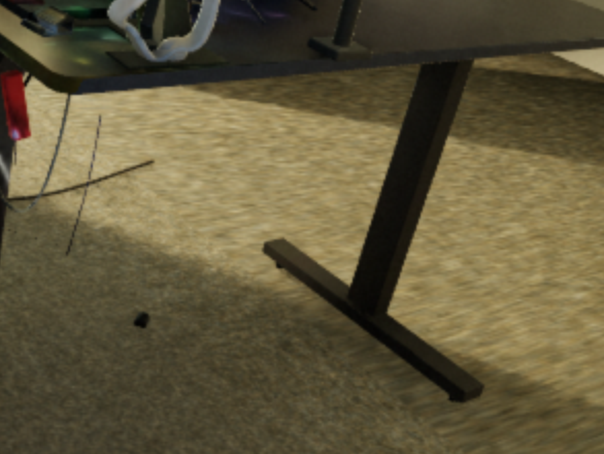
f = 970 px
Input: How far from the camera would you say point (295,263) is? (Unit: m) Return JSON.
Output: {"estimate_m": 2.26}
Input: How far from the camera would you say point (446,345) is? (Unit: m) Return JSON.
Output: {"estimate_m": 2.21}
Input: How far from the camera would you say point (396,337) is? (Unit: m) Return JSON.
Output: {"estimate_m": 2.08}
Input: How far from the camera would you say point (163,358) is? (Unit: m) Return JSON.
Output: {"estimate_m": 1.89}
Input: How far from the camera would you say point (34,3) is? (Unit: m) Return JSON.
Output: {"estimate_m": 1.09}
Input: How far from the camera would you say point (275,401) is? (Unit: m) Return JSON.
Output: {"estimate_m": 1.86}
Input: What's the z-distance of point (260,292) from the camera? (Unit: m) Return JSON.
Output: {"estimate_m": 2.21}
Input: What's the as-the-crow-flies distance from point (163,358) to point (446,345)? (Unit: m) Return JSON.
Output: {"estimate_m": 0.66}
